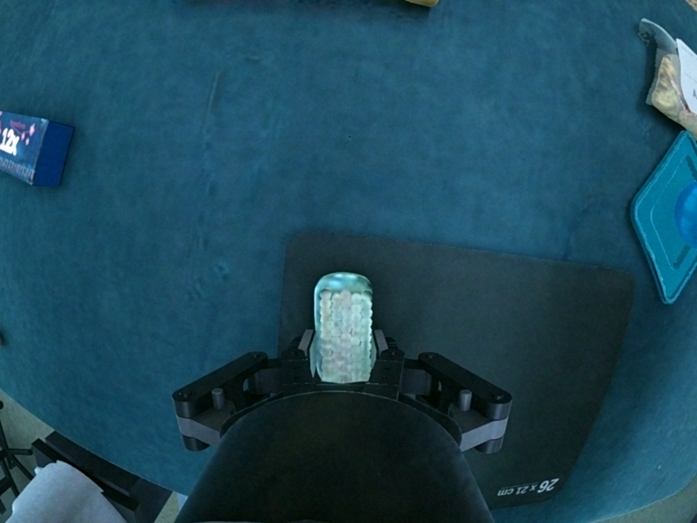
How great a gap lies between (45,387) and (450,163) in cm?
45.0

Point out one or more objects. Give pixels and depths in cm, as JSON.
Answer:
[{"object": "dark blue box", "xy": [39, 158], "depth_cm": 17.6}, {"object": "light green brush", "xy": [346, 339], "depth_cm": 18.9}]

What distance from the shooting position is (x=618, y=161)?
205 millimetres

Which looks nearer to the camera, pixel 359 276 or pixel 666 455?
pixel 359 276

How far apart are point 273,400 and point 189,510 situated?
74 mm

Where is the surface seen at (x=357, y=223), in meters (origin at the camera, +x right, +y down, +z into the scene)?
(0.006, -0.025, 0.215)

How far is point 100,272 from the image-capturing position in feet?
0.73

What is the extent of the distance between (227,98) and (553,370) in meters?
0.32

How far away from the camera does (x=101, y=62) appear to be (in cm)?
19.8

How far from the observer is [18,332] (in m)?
0.23

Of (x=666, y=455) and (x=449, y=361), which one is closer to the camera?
(x=449, y=361)

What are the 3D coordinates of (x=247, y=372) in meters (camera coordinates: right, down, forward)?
(-0.046, 0.050, 0.141)

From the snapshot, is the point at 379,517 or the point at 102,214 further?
the point at 102,214

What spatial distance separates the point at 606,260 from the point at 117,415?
1.493 feet

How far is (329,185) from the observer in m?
0.21

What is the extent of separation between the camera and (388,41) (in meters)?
0.20

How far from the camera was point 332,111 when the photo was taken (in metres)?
0.20

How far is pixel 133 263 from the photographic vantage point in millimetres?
220
